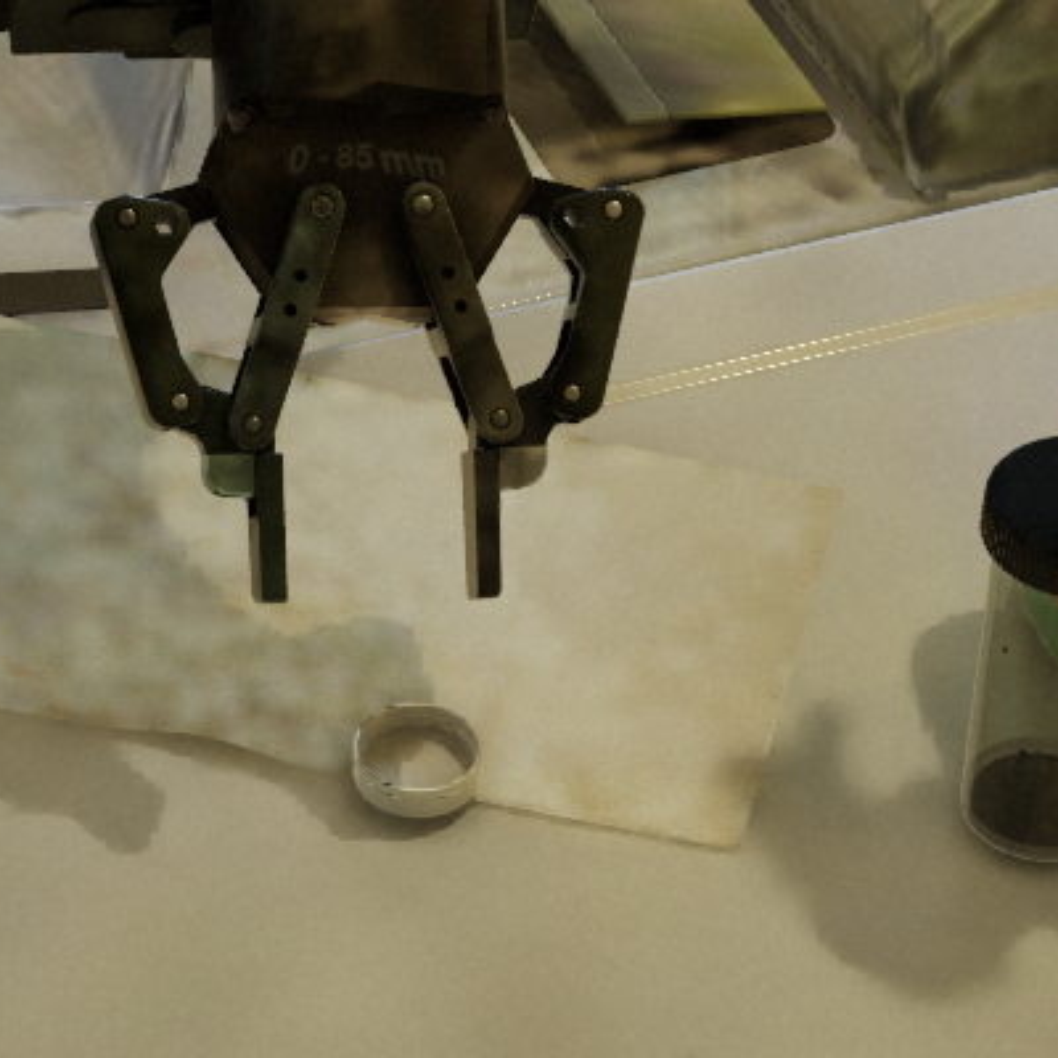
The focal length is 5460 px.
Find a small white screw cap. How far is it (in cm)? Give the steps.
Position in the image: (429, 763)
Endpoints: (354, 760), (480, 760)
Size in pixels = 480 - 354 = 126 px
Real size ≈ 3.4 cm
Distance = focal length * real size / size in pixels = 5460 * 3.4 / 126 = 147.3 cm
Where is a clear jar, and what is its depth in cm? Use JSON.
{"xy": [1022, 765], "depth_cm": 137.4}
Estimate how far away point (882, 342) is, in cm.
155.4
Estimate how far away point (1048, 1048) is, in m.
1.35
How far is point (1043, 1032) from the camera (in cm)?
135.2
